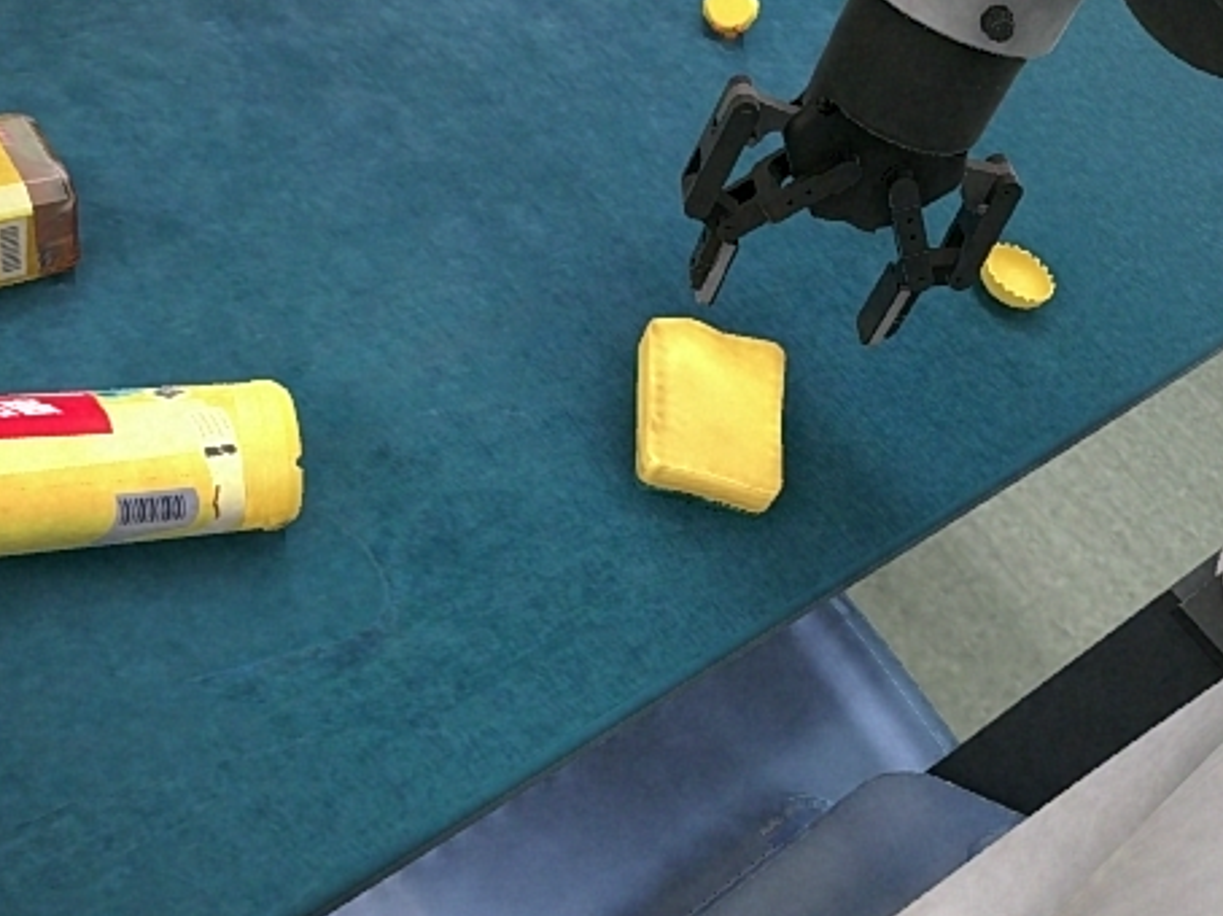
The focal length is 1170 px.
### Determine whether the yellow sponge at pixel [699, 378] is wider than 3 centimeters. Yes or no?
yes

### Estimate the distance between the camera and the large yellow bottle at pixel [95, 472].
Around 42 centimeters.

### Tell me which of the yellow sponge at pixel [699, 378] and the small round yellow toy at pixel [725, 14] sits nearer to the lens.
The yellow sponge, I think.

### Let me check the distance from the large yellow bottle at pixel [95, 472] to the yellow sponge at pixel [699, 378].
They're about 28 centimeters apart.

